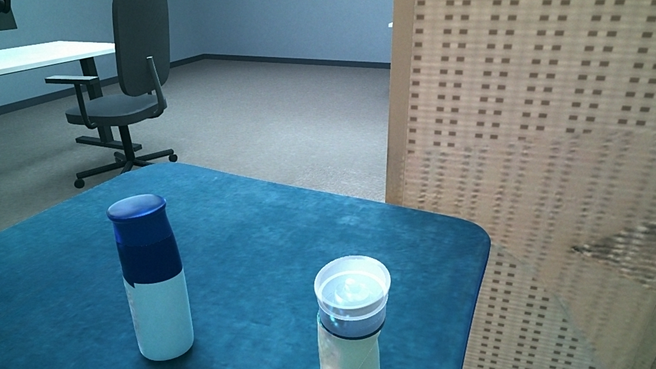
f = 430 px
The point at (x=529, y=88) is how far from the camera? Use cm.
62.0

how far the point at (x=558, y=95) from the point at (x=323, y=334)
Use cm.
50.0

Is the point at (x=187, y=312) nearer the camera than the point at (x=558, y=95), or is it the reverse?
point at (x=187, y=312)

